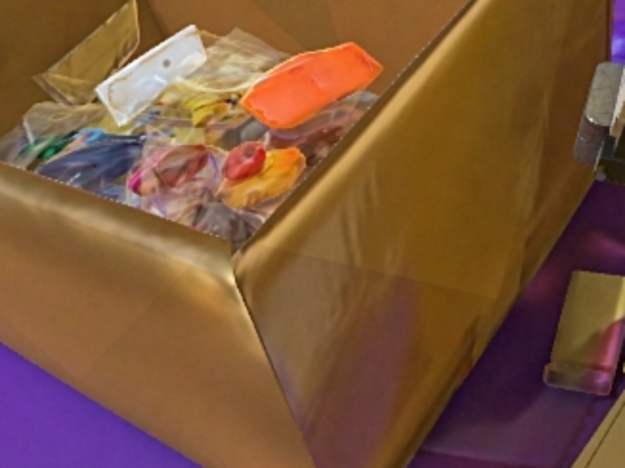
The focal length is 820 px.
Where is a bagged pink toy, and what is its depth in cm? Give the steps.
Location: (174, 170)
Edge pixels: (136, 164), (223, 193)
Apparent size = √((223 - 136)² + (193 - 164)²) = 92 px
Physical size ≈ 5.0 cm
Distance = focal length × physical size / apparent size = 820 × 5.0 / 92 = 44.6 cm
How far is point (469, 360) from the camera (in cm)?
43.7
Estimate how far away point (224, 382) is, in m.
0.321
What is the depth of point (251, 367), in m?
0.293
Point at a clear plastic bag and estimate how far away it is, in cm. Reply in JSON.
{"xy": [222, 71], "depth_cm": 53.8}
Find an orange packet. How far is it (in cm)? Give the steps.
Location: (329, 92)
Edge pixels: (252, 113), (381, 65)
Apparent size = √((381 - 252)² + (113 - 65)²) = 138 px
Physical size ≈ 8.6 cm
Distance = focal length × physical size / apparent size = 820 × 8.6 / 138 = 51.1 cm
